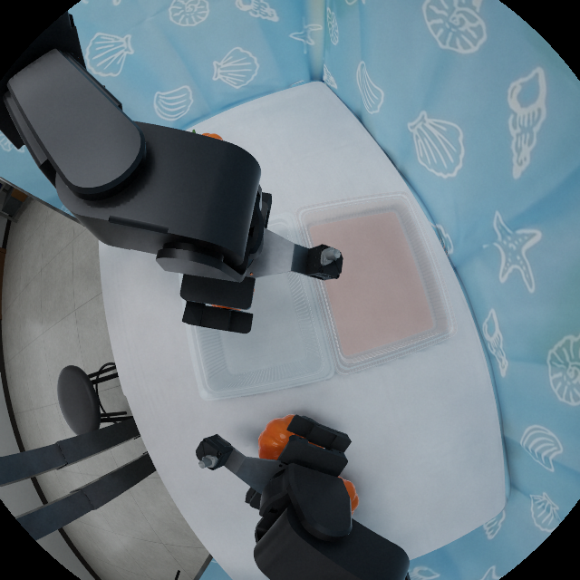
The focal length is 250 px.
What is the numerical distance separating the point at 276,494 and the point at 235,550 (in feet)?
1.234

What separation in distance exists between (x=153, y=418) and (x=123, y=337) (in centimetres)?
15.7

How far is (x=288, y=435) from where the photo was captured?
26.3 cm

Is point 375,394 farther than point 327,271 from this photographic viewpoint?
Yes

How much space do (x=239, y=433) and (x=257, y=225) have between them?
1.027 feet

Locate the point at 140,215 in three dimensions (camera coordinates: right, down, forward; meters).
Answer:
(-0.066, -0.033, 0.091)

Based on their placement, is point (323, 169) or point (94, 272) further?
point (94, 272)

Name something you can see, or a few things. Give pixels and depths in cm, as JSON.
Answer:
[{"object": "stool", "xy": [72, 402], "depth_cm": 66.1}]

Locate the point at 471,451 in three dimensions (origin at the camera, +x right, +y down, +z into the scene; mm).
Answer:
(304, 271, 269)

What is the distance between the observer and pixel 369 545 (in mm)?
98

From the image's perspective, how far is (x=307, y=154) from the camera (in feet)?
1.316

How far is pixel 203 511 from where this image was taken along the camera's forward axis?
0.300 meters

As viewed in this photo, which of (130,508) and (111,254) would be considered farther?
(130,508)

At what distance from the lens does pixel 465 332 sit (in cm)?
31.2

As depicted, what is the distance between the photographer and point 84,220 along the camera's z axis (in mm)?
85

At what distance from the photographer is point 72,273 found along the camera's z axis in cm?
134.5

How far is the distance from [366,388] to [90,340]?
5.533ft

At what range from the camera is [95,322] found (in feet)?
4.043
